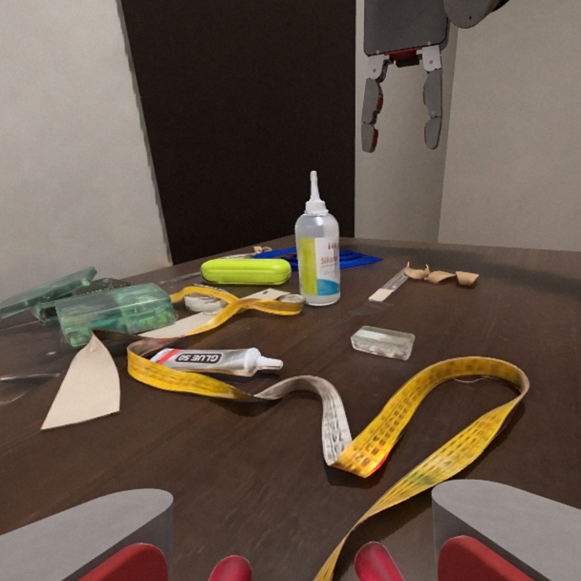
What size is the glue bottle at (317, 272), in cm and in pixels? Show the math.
Physical size ≈ 12.0 cm
Edge pixels: (316, 214), (318, 305)
Size in the image = √((318 − 316)² + (305 − 214)²) = 91 px
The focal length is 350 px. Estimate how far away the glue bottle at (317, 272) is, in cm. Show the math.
Distance from the camera = focal length × physical size / size in the image = 350 × 12.0 / 91 = 46.2 cm
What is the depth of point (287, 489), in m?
0.196
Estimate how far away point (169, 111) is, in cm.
71.1
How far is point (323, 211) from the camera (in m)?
0.446
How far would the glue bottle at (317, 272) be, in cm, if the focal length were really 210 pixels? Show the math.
Distance from the camera = focal length × physical size / size in the image = 210 × 12.0 / 91 = 27.7 cm
